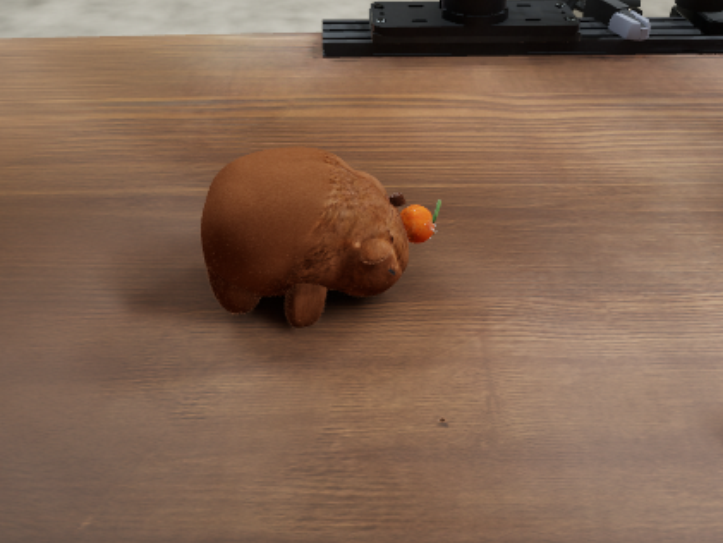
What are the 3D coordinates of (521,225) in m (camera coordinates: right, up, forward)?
(0.108, 0.032, 0.467)

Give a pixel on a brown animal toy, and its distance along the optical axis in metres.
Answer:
(297,195), 0.359 metres

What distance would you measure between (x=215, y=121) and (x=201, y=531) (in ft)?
1.191

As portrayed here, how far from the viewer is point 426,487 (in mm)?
318

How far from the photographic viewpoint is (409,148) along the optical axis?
21.42 inches

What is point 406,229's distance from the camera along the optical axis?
39.5 centimetres

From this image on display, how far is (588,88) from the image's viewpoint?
626mm

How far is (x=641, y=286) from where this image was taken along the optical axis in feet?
1.378

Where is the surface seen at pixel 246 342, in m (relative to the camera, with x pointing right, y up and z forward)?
(-0.061, -0.037, 0.387)

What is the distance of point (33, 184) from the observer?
50.6 centimetres

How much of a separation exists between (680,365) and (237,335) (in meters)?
0.238

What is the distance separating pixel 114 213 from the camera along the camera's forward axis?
1.571ft

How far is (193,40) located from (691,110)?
47.7 centimetres

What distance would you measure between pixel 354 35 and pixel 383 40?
3.5cm

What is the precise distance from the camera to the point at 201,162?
529 millimetres
